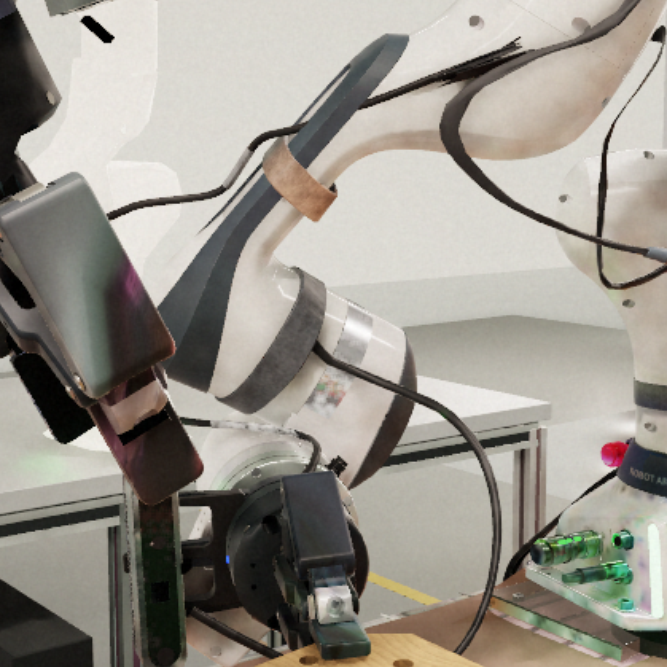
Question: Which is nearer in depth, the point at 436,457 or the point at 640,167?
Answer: The point at 640,167

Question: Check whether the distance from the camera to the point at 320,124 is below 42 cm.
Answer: No

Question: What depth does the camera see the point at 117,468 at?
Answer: 169.9 cm

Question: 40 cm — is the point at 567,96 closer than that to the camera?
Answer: No

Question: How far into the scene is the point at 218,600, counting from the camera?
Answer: 73.6 cm

